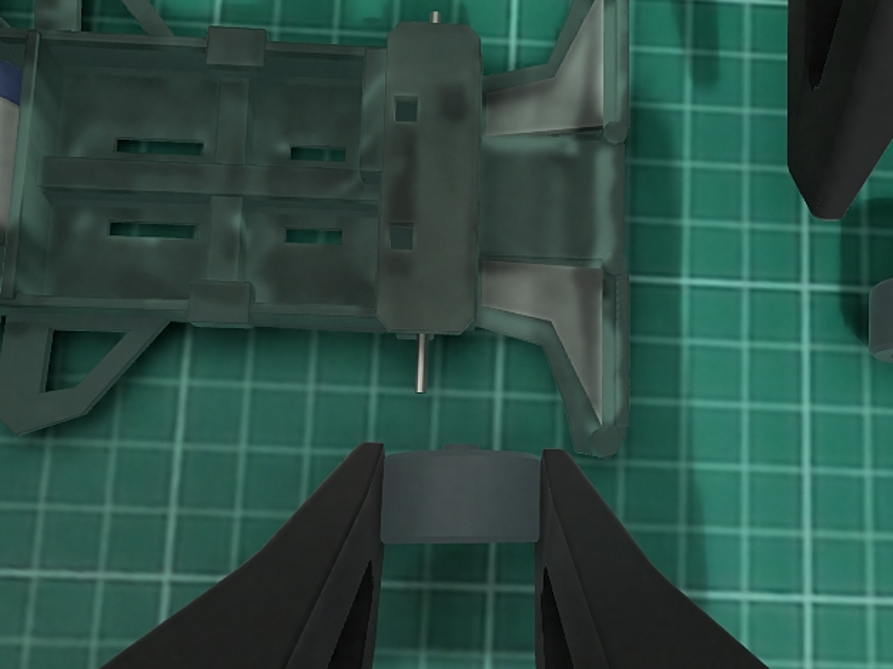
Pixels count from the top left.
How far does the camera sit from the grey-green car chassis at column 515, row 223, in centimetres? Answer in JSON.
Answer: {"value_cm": 14.6}
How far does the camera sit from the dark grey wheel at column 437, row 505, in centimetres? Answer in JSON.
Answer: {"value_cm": 10.7}
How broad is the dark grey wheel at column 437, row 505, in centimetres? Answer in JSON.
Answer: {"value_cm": 1.9}
